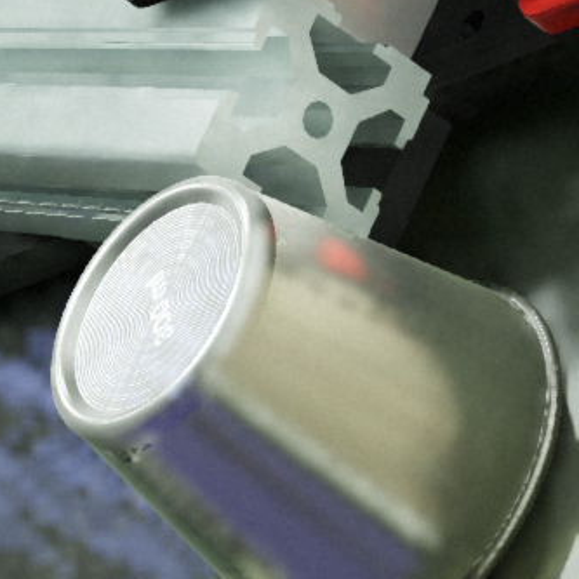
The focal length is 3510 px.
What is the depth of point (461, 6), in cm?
63.6
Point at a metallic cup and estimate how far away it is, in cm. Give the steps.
Position in the image: (173, 366)
Endpoints: (62, 314), (535, 499)
Apparent span = √((535 - 62)² + (499 - 314)²) = 508 px
Physical span ≈ 8.4 cm
Depth = focal length · physical span / apparent span = 3510 · 8.4 / 508 = 58.0 cm
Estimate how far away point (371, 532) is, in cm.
56.2
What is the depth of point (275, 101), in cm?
61.6
